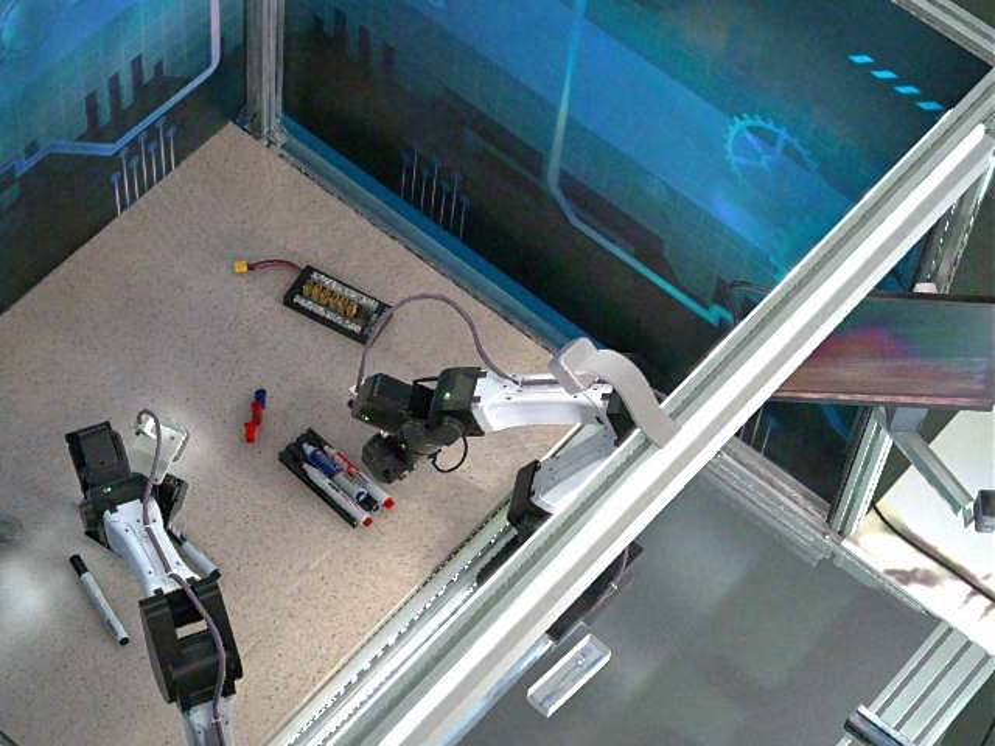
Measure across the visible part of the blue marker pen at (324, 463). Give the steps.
Actual span ~ 11.9 cm
Endpoints: (300, 441), (363, 498)
Apparent span = sqrt((363 - 300)**2 + (498 - 441)**2) = 85 px
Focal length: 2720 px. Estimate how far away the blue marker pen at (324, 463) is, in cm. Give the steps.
Depth = focal length * actual span / apparent span = 2720 * 11.9 / 85 = 380.8 cm
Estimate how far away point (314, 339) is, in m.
3.762
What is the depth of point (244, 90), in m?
3.940
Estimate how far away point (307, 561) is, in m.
3.569
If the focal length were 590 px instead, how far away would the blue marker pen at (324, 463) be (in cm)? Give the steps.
Depth = focal length * actual span / apparent span = 590 * 11.9 / 85 = 82.6 cm
